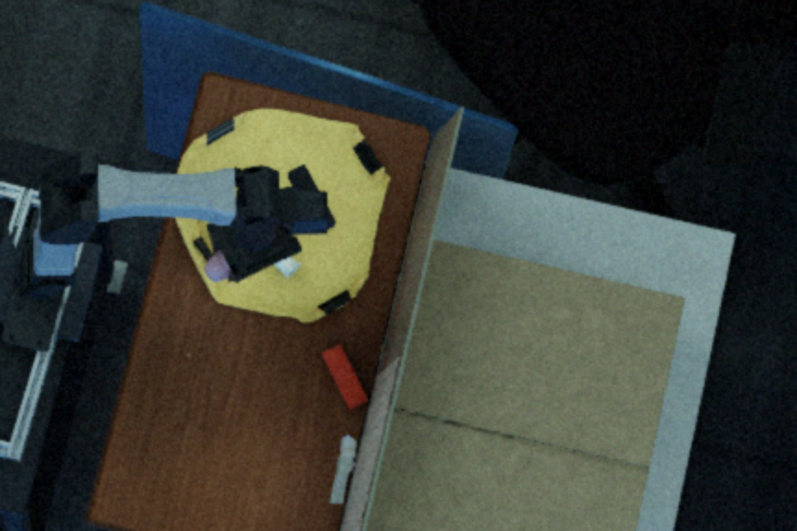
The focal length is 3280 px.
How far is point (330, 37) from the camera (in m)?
5.412
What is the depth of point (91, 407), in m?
5.261
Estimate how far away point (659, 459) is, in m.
4.642
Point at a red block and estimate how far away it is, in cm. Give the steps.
Position in the image: (346, 374)
Edges: (331, 349), (358, 405)
Span in pixels = sqrt((358 - 331)**2 + (405 - 349)**2) = 62 px
Real span ~ 8.7 cm
Depth = focal length * real span / span in pixels = 3280 * 8.7 / 62 = 460.3 cm
